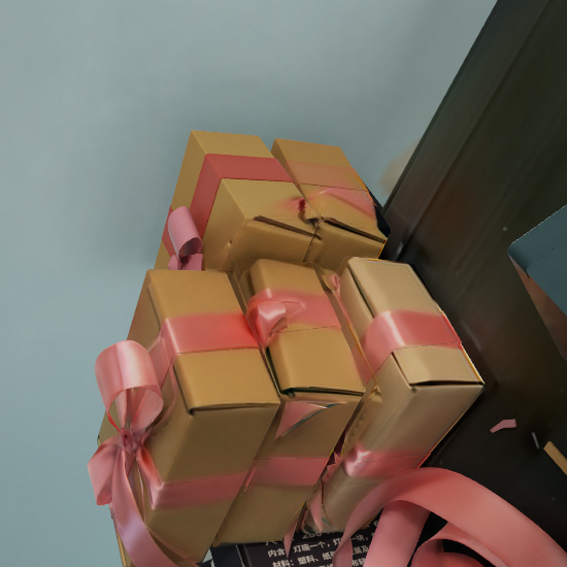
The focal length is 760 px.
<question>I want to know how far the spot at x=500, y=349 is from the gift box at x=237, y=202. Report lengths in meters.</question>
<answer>~0.147 m</answer>
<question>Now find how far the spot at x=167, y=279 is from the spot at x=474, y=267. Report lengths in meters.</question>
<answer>Straight line: 0.154 m.</answer>
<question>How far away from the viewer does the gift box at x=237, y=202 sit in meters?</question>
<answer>It's 0.379 m away.</answer>
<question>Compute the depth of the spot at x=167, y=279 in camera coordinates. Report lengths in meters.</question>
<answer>I'd say 0.359 m.</answer>
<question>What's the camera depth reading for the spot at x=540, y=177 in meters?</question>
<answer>Approximately 0.354 m.</answer>
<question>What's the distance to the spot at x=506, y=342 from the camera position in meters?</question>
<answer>Roughly 0.365 m from the viewpoint.</answer>
